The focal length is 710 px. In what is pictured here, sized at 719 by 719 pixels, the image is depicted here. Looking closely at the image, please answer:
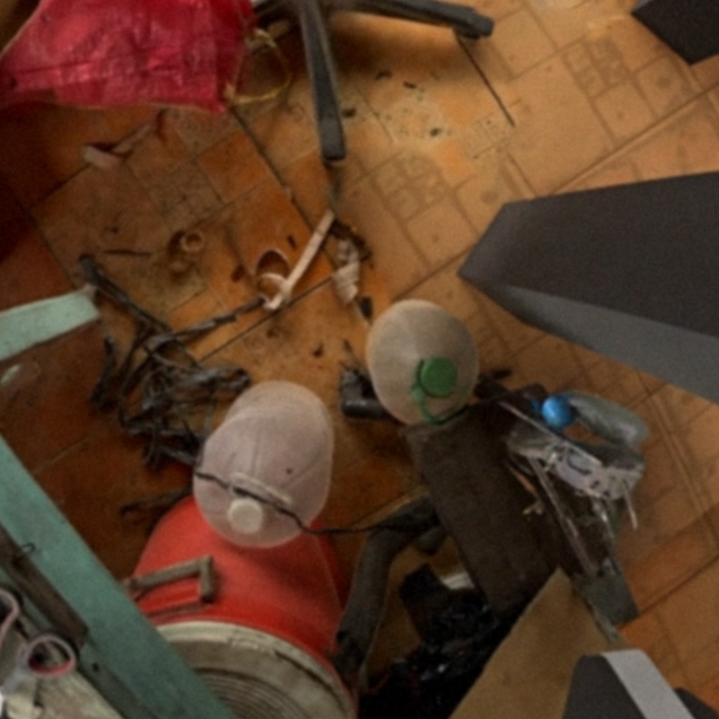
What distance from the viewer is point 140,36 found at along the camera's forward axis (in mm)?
857

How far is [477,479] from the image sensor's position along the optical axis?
0.854m

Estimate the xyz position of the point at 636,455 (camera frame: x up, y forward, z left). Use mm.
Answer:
(-110, 813, -335)

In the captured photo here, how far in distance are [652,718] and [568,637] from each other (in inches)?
34.06

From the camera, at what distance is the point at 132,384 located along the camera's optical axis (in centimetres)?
110.8

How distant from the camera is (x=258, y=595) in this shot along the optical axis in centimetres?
79.4

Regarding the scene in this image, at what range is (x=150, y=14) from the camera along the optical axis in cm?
84.2

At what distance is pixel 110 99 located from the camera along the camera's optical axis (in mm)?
906

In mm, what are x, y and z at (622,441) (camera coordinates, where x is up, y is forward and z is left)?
(-94, 821, -318)

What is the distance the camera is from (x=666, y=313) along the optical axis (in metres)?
0.463

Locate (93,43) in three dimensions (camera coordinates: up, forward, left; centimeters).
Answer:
(43.1, 84.9, 34.5)

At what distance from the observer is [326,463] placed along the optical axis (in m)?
0.886

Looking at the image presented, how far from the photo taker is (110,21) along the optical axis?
2.745 feet
